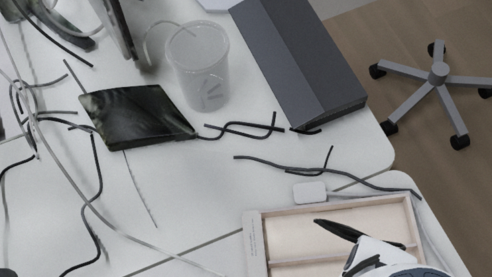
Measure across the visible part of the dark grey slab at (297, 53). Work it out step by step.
Physical span ≈ 14.8 cm
Opposite edges: (262, 73), (330, 36)
Apparent span = sqrt((330 - 262)^2 + (73 - 36)^2) = 77 px
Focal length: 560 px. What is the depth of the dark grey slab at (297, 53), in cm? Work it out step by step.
Depth = focal length * physical span / apparent span = 560 * 14.8 / 77 = 107.6 cm
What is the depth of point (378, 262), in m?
0.55
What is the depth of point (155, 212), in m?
0.96
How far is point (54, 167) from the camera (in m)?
1.01
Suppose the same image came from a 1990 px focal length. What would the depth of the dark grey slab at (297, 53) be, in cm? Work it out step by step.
Depth = focal length * physical span / apparent span = 1990 * 14.8 / 77 = 382.5 cm
